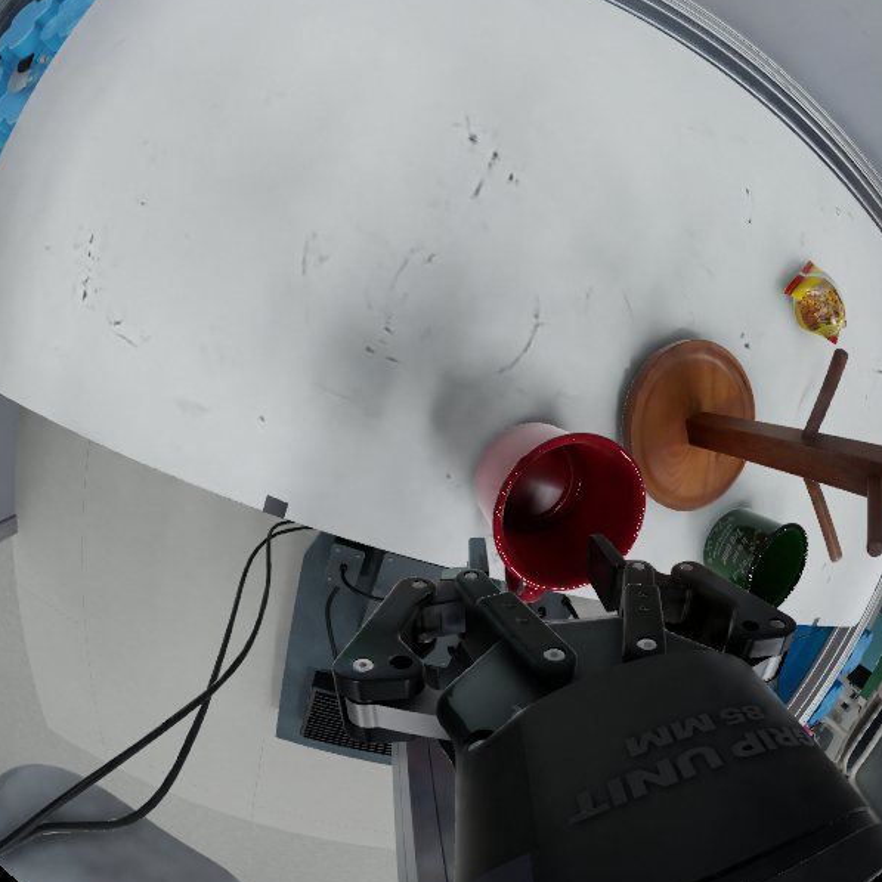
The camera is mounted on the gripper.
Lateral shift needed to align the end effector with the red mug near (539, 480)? Roughly 1.0 inches to the right.
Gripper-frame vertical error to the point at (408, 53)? It's 14.4 inches up in the gripper's frame.
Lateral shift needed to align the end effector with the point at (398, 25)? Roughly 3.5 inches to the left.
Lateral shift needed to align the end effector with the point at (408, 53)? Roughly 3.1 inches to the left.
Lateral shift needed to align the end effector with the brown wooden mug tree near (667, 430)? Roughly 5.2 inches to the right.
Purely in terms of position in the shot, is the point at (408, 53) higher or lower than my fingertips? In the shot, the point at (408, 53) appears higher than the fingertips.
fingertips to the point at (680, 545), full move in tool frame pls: Move 6.9 inches to the right, 2.9 inches down and 6.2 inches forward.
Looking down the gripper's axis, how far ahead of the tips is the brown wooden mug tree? Still 5.2 inches.
